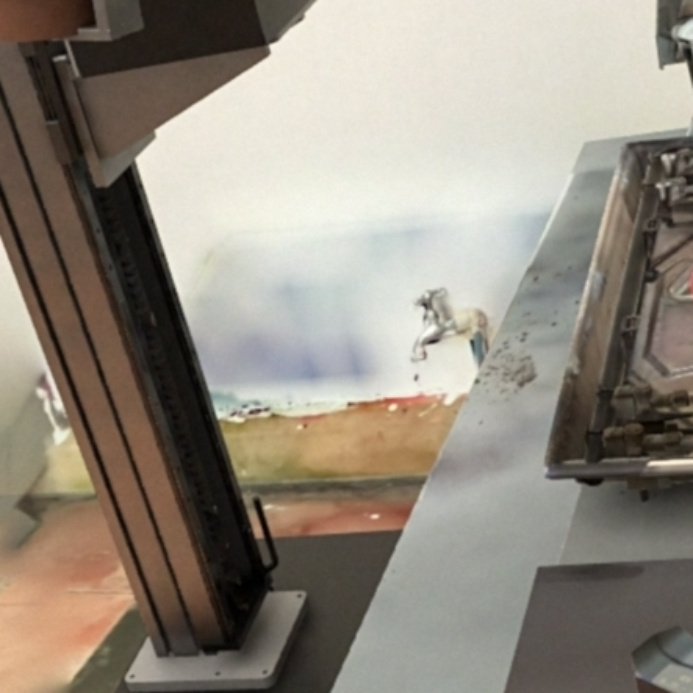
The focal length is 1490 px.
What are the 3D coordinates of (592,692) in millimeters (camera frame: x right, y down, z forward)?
(134, 189, 802)

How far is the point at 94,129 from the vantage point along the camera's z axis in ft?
4.741

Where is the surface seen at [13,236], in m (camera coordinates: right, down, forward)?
(-0.343, -0.112, 1.554)

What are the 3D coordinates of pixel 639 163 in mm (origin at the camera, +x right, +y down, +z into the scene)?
(268, -167, 1384)

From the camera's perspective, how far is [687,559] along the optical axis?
89.3 cm

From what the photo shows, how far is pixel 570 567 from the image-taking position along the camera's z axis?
0.914 metres

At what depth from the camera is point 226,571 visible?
1.737 metres

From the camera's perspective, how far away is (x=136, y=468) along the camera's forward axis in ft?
5.481

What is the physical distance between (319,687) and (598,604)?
86.1 centimetres

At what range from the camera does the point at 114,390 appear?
1.576 m

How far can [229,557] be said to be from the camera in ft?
5.676

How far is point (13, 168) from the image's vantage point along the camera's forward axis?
59.68 inches

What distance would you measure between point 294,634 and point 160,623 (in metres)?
0.162

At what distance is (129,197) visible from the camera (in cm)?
160.3
